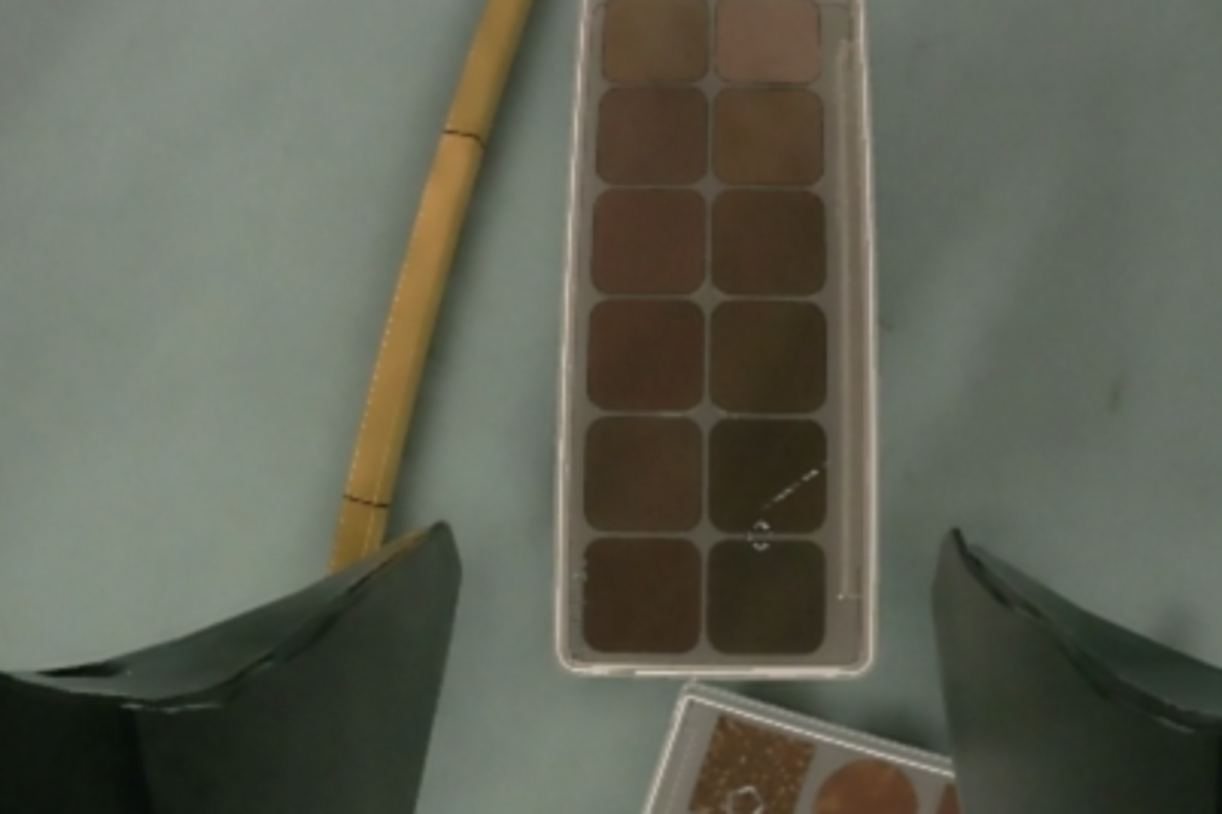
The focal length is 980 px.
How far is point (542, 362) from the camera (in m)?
0.171
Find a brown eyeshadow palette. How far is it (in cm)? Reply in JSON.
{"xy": [691, 414], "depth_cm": 15.8}
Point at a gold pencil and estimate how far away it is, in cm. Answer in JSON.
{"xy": [442, 195], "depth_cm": 16.7}
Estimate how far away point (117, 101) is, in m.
0.177
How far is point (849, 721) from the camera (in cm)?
16.6
